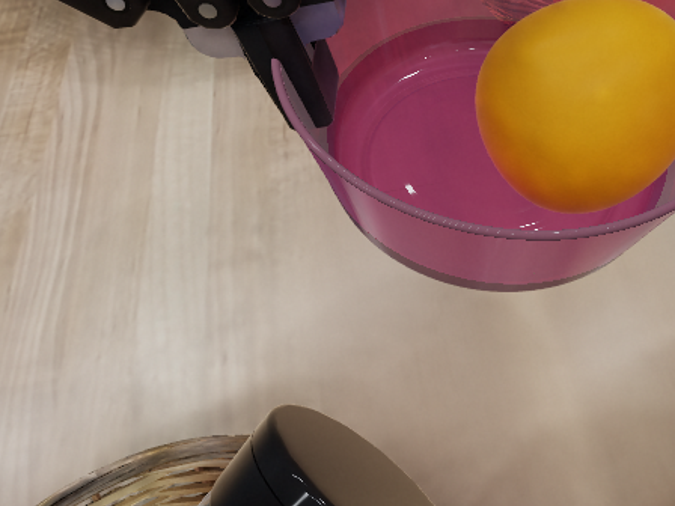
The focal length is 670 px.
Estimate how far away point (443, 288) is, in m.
0.27
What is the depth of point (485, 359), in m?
0.25
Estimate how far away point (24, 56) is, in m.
0.36
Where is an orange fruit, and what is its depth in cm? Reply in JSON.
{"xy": [558, 121], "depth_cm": 15.4}
